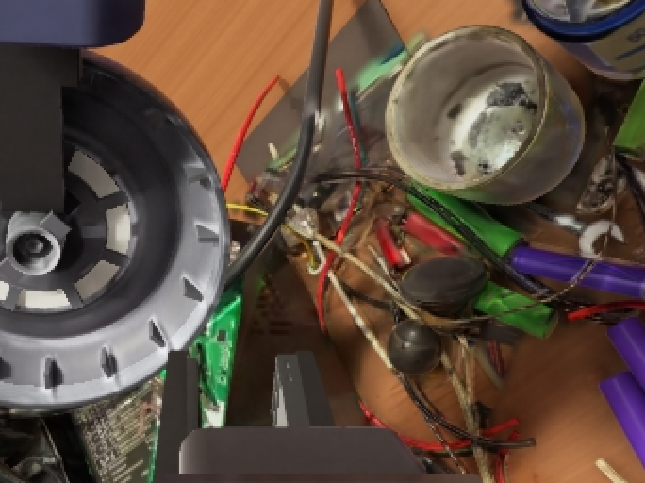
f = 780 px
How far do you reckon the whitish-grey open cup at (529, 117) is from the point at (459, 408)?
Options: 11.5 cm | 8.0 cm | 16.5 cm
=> 16.5 cm
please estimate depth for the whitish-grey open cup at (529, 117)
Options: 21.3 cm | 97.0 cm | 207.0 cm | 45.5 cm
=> 45.5 cm
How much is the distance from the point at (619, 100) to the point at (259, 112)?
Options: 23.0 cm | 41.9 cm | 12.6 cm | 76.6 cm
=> 23.0 cm
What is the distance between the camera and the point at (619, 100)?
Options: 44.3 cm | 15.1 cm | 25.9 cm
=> 44.3 cm
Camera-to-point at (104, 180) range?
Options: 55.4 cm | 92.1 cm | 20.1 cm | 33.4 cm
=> 20.1 cm
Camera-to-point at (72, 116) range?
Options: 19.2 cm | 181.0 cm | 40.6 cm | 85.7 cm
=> 19.2 cm
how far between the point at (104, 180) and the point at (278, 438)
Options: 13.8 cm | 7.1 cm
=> 13.8 cm
